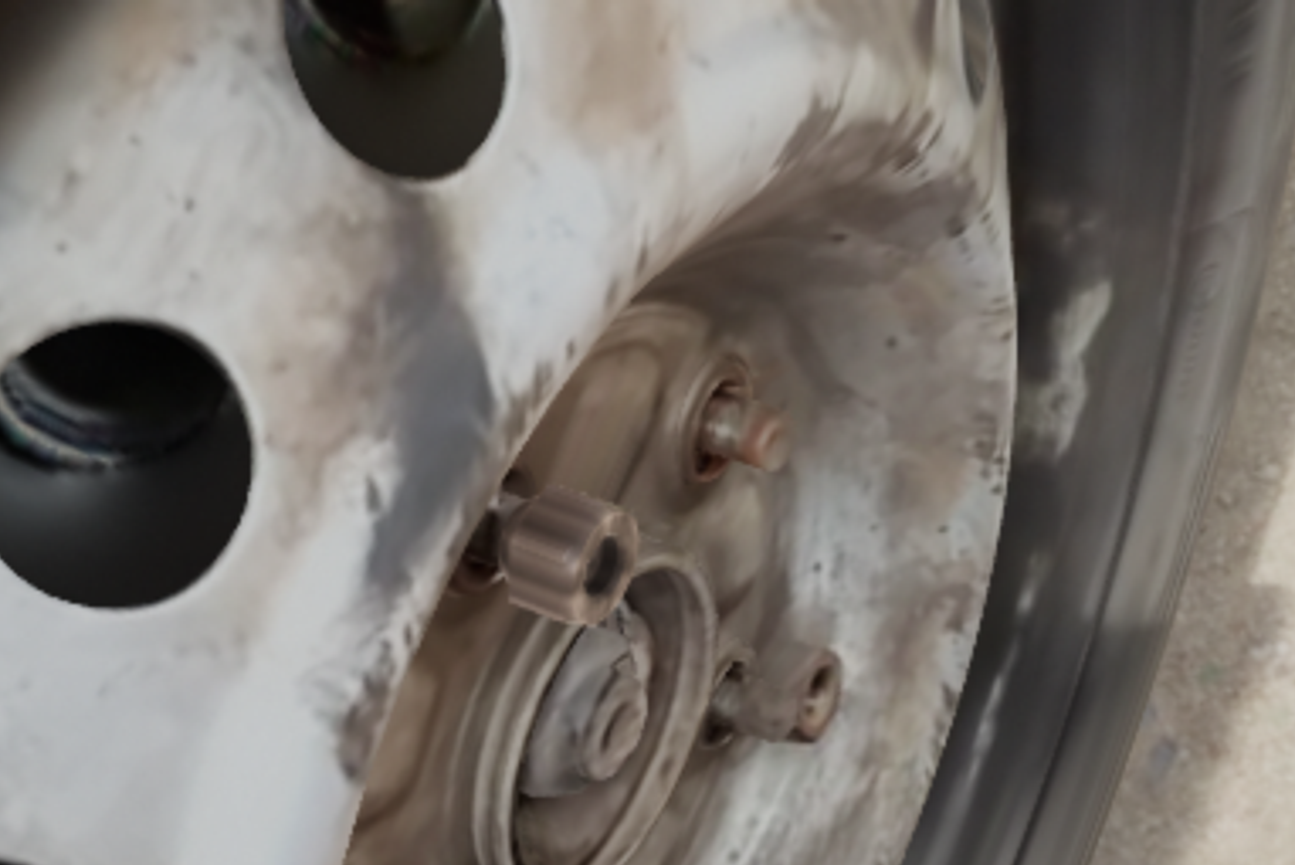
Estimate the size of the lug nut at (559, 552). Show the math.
Real size ~ 2.2 cm
Opposite edges: (502, 532), (630, 578)
Apparent size = sqrt((630 - 502)**2 + (578 - 532)**2) = 136 px
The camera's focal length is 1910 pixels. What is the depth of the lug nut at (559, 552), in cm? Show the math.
Distance from the camera = focal length * real size / apparent size = 1910 * 2.2 / 136 = 30.9 cm
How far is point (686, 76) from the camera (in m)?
0.260
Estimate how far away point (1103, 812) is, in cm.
59.1
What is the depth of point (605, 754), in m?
0.347
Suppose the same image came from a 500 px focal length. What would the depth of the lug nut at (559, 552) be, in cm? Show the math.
Distance from the camera = focal length * real size / apparent size = 500 * 2.2 / 136 = 8.1 cm
